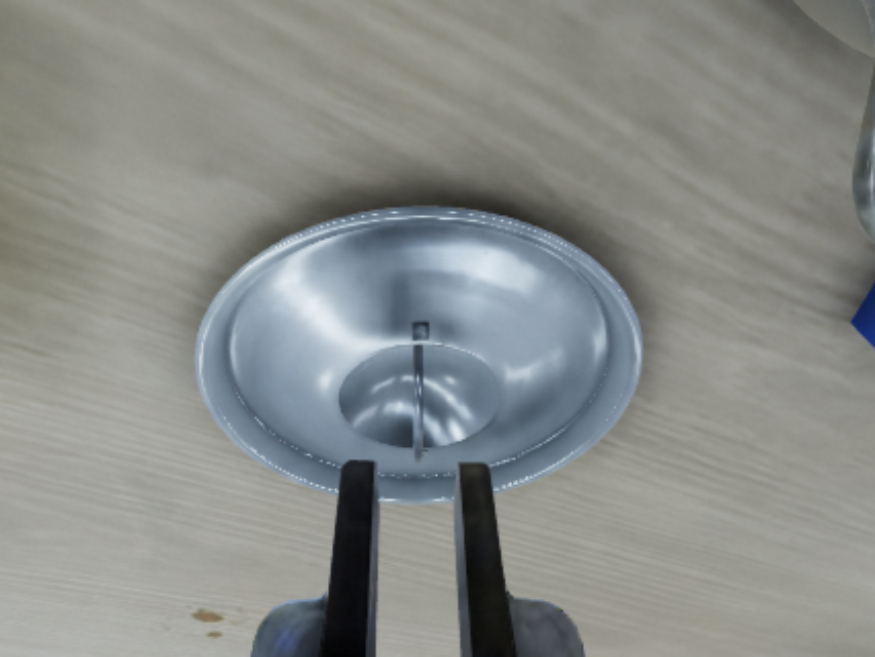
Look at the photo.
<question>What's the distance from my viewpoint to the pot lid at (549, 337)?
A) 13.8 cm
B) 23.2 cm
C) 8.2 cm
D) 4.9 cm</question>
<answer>A) 13.8 cm</answer>
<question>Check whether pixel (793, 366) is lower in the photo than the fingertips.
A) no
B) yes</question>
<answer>A) no</answer>
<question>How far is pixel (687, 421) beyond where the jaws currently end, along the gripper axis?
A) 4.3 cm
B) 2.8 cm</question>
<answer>A) 4.3 cm</answer>
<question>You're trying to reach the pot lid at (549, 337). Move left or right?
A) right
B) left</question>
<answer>A) right</answer>
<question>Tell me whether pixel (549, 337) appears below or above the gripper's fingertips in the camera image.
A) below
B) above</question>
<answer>B) above</answer>
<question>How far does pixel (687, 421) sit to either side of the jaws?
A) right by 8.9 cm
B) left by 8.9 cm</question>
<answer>A) right by 8.9 cm</answer>
